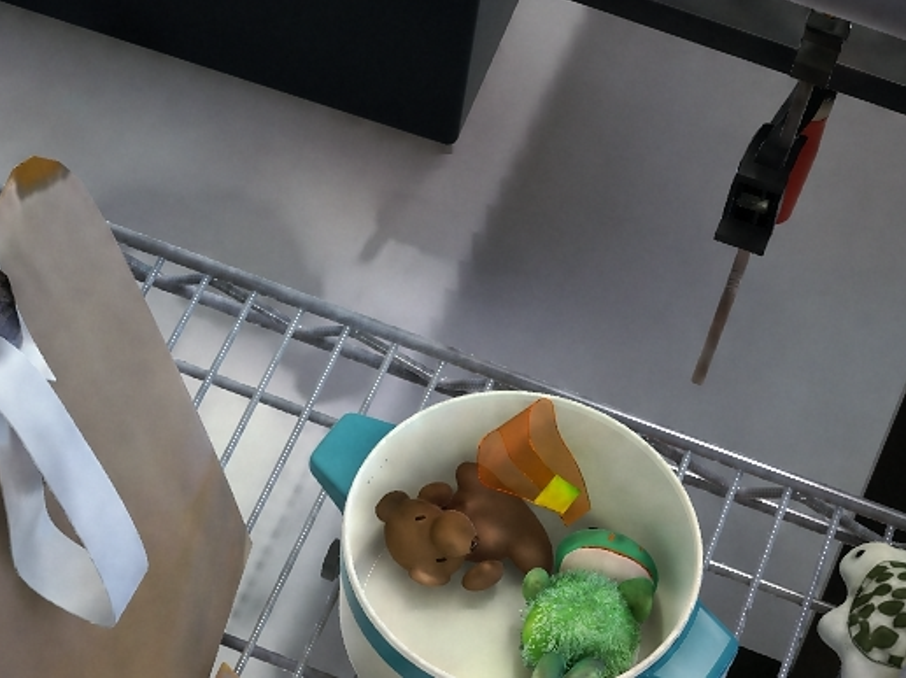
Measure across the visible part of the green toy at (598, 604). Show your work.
True size ≈ 4.5 cm
Opposite edges: (525, 599), (651, 609)
Size in pixels = √((651 - 525)² + (609 - 599)²) = 126 px
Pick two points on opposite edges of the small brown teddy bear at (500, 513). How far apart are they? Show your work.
True size ≈ 7.2 cm
Opposite edges: (408, 571), (578, 465)
Size in pixels = √((578 - 408)² + (571 - 465)²) = 200 px
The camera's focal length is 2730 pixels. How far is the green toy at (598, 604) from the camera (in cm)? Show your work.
Distance from the camera = focal length · true size / size in pixels = 2730 · 4.5 / 126 = 97.5 cm
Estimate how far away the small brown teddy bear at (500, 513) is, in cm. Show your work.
Distance from the camera = focal length · true size / size in pixels = 2730 · 7.2 / 200 = 98.3 cm
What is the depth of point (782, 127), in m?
1.144
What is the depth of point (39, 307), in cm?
84.4
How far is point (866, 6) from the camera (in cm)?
9.7
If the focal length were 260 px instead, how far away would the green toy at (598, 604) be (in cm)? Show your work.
Distance from the camera = focal length · true size / size in pixels = 260 · 4.5 / 126 = 9.3 cm
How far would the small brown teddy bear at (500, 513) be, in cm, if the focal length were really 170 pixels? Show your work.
Distance from the camera = focal length · true size / size in pixels = 170 · 7.2 / 200 = 6.1 cm
